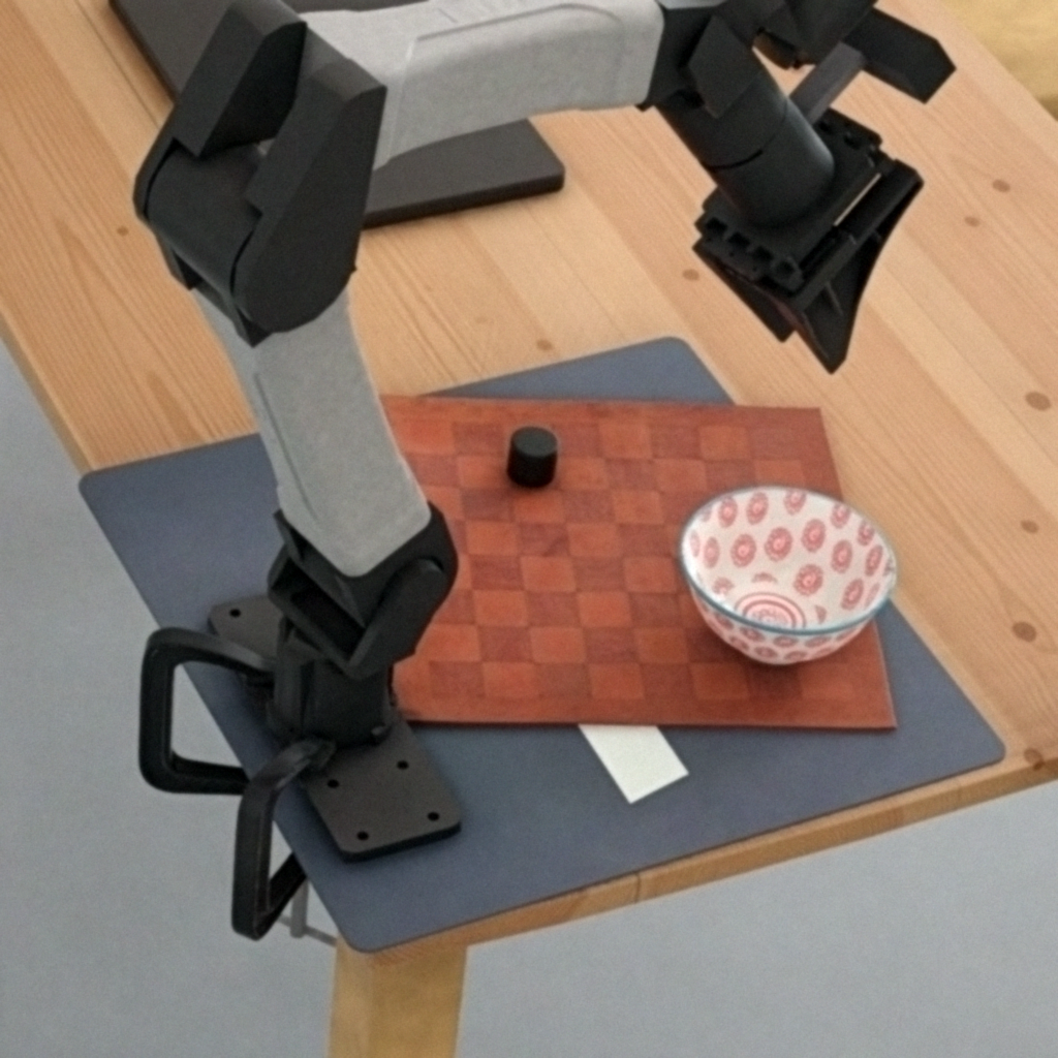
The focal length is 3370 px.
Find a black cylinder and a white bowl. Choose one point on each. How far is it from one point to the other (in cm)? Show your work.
Black cylinder: at (535, 443), depth ≈ 196.2 cm
White bowl: at (781, 558), depth ≈ 191.0 cm
Gap in the image plane ≈ 15.4 cm
Depth gap = 196.2 - 191.0 = 5.2 cm
Total distance = sqrt(gap in the image plane^2 + depth gap^2) = sqrt(15.4^2 + 5.2^2) = 16.3 cm
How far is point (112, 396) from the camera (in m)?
2.01
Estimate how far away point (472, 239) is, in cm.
215.7
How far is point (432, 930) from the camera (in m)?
1.71
